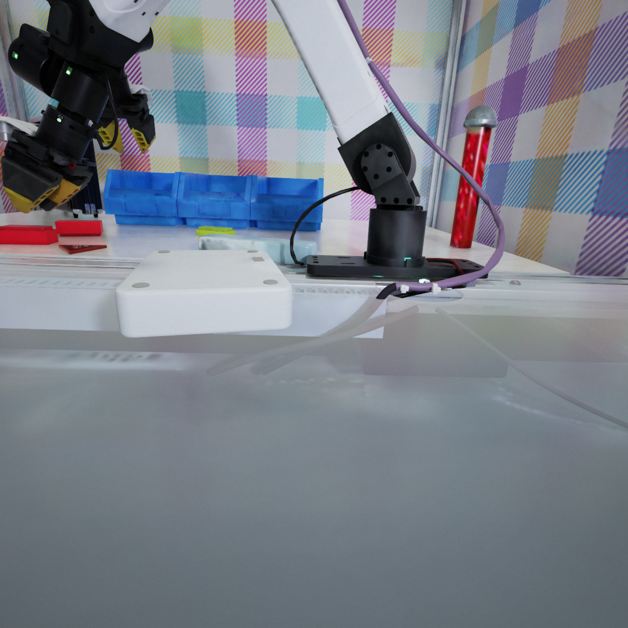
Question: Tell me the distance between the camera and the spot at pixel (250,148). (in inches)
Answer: Approx. 43.6 inches.

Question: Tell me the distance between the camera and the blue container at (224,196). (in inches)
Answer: Approx. 30.5 inches.

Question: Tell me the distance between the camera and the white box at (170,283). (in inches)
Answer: Approx. 9.4 inches.

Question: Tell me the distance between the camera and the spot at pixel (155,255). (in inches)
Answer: Approx. 12.9 inches.

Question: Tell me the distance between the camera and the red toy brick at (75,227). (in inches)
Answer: Approx. 24.1 inches.

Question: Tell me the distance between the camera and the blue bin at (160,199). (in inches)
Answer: Approx. 30.3 inches.

